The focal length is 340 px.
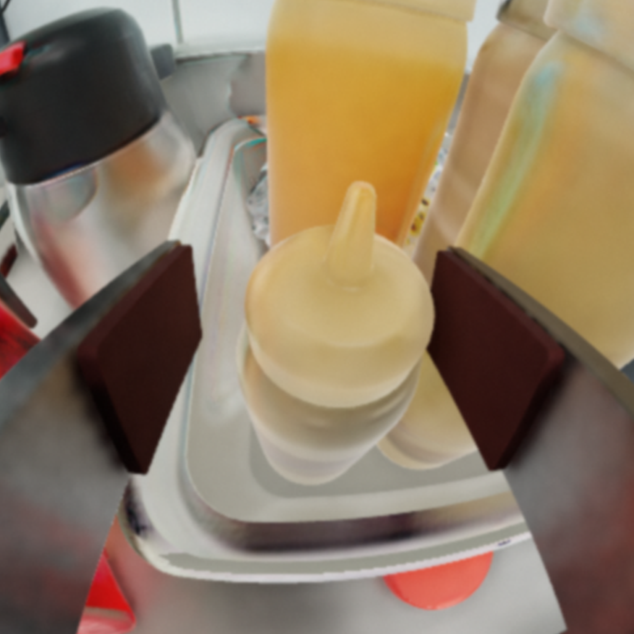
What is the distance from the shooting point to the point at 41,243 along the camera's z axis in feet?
0.426

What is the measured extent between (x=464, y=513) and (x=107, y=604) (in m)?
0.167

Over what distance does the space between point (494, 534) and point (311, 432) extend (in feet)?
0.232

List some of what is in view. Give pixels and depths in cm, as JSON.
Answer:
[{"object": "small squeeze bottle", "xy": [291, 424], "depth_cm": 7.7}, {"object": "silver black thermal jug", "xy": [92, 141], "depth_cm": 11.1}]

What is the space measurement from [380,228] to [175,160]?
0.110m

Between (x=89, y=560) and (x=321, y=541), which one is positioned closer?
(x=89, y=560)

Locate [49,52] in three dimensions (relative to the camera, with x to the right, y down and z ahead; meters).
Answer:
(-0.103, -0.105, 0.074)

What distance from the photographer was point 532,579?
0.451 ft

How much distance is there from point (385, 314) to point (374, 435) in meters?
0.037

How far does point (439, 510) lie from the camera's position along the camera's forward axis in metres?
0.088

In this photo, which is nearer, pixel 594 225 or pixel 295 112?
pixel 594 225

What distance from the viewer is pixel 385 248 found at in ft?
0.235

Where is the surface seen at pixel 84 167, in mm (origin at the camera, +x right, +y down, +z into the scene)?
(-102, -67, 116)

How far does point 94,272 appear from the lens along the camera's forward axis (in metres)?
0.151

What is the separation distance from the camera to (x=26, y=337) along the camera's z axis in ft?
0.502

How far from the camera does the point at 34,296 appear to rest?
0.227 m

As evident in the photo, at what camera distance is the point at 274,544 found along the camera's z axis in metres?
0.080

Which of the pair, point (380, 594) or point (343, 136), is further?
point (380, 594)
